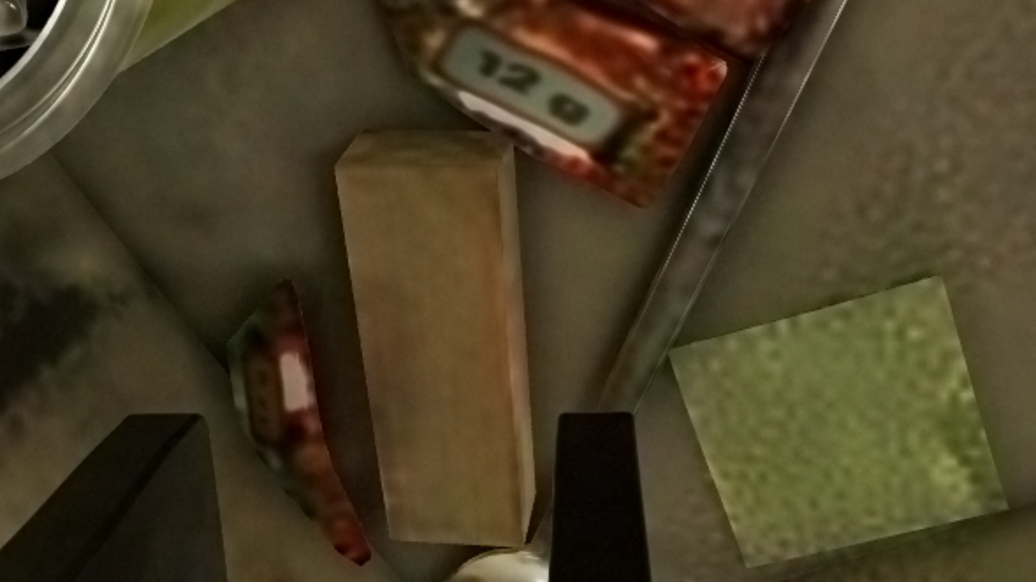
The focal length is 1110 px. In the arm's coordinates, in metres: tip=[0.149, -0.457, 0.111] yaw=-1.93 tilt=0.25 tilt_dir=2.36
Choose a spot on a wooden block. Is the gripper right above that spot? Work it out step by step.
Wooden block: pixel (407, 190)
Where the gripper would land: (526, 169)
Error right in the image ≈ -0.015 m
Error up in the image ≈ 0.003 m
Image right, in the arm's axes = (cos(yaw), sin(yaw)) = (cos(-1.93), sin(-1.93)) = (-0.352, -0.936)
Image up, in the arm's axes = (-sin(yaw), cos(yaw)) = (0.936, -0.352)
Move = error right · image right + error up · image up = -0.015 · (-0.352, -0.936) + 0.003 · (0.936, -0.352) = (0.008, 0.013) m
New position = tip + move = (0.149, -0.457) + (0.008, 0.013) = (0.157, -0.444) m
Distance to move = √(0.008² + 0.013²) = 0.015 m
Lined up (within 0.02 m)? 0.015 < 0.02, so yes
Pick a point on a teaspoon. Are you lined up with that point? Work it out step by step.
Teaspoon: pixel (809, 32)
Where the gripper would land: (526, 169)
Error right in the image ≈ 0.043 m
Error up in the image ≈ 0.026 m
Image right, in the arm's axes = (cos(yaw), sin(yaw)) = (cos(-1.93), sin(-1.93)) = (-0.352, -0.936)
Image up, in the arm's axes = (-sin(yaw), cos(yaw)) = (0.936, -0.352)
Move = error right · image right + error up · image up = 0.043 · (-0.352, -0.936) + 0.026 · (0.936, -0.352) = (0.009, -0.049) m
New position = tip + move = (0.149, -0.457) + (0.009, -0.049) = (0.158, -0.506) m
Distance to move = √(0.009² + (-0.049)²) = 0.050 m
Lined up (within 0.02 m)? 0.050 ≥ 0.02, so no
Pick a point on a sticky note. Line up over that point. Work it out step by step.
Sticky note: pixel (776, 421)
Where the gripper would land: (526, 169)
Error right in the image ≈ 0.043 m
Error up in the image ≈ -0.045 m
Image right, in the arm's axes = (cos(yaw), sin(yaw)) = (cos(-1.93), sin(-1.93)) = (-0.352, -0.936)
Image up, in the arm's axes = (-sin(yaw), cos(yaw)) = (0.936, -0.352)
Move = error right · image right + error up · image up = 0.043 · (-0.352, -0.936) + (-0.045) · (0.936, -0.352) = (-0.057, -0.024) m
New position = tip + move = (0.149, -0.457) + (-0.057, -0.024) = (0.092, -0.481) m
Distance to move = √((-0.057)² + (-0.024)²) = 0.062 m
Lined up before the move (within 0.02 m)? 0.062 ≥ 0.02, so no
